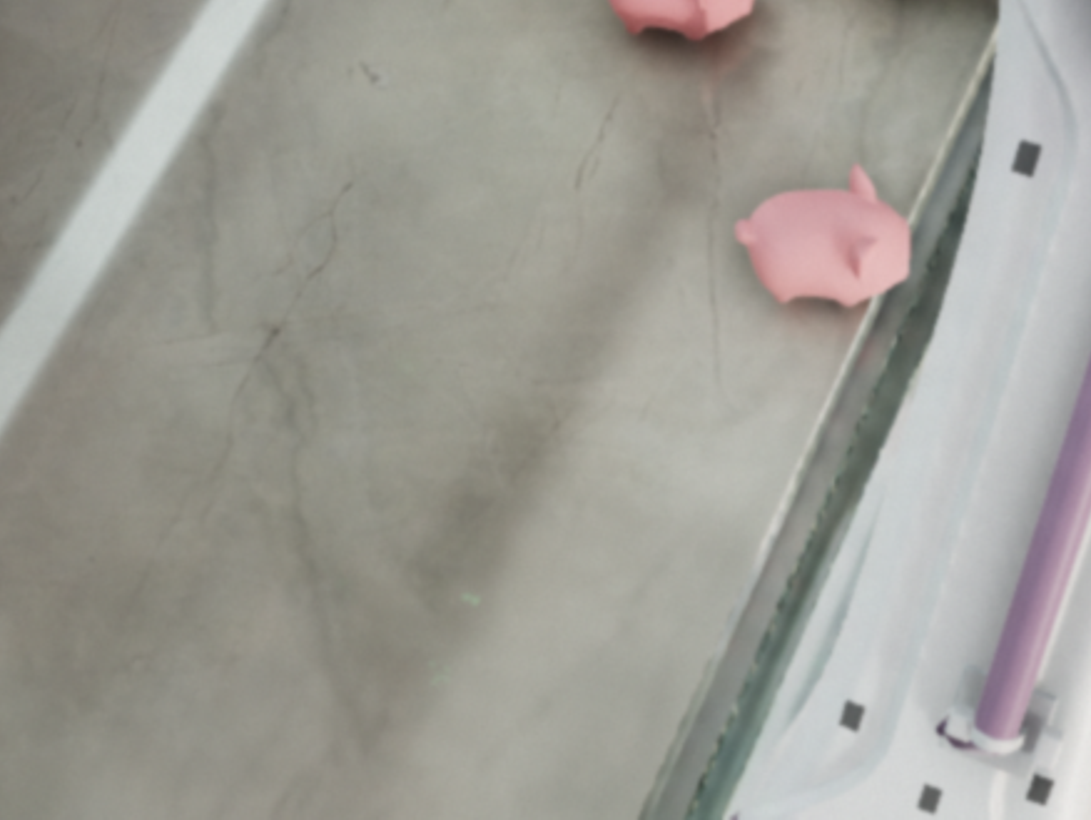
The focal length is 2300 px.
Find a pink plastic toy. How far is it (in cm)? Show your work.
Location: (820, 262)
Edges: (757, 272), (898, 216)
Apparent span = √((898 - 757)² + (272 - 216)²) = 152 px
True span ≈ 4.2 cm
Depth = focal length × true span / apparent span = 2300 × 4.2 / 152 = 63.6 cm
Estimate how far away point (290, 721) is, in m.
0.597
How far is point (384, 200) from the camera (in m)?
0.667
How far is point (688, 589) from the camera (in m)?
0.614
